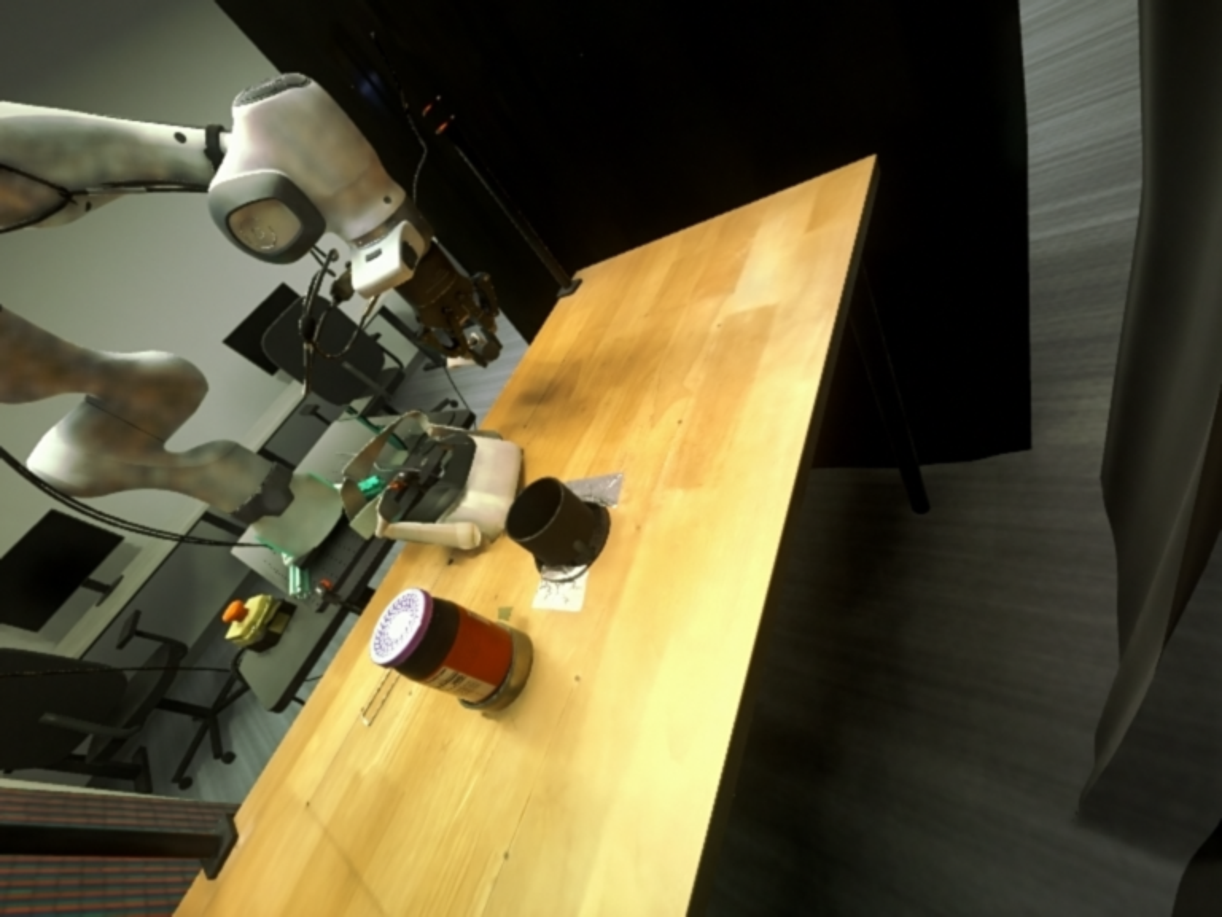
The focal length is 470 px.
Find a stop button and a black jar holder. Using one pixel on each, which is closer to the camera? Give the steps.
Stop button: pixel (260, 631), depth ≈ 82.1 cm
Black jar holder: pixel (554, 532), depth ≈ 46.8 cm
Comparison: 46.8 < 82.1
Answer: black jar holder
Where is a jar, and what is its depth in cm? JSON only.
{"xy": [476, 648], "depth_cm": 41.3}
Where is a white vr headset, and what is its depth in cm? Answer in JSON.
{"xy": [490, 486], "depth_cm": 61.8}
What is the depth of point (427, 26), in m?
0.764
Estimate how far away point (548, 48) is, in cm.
72.8
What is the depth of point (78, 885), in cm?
91.6
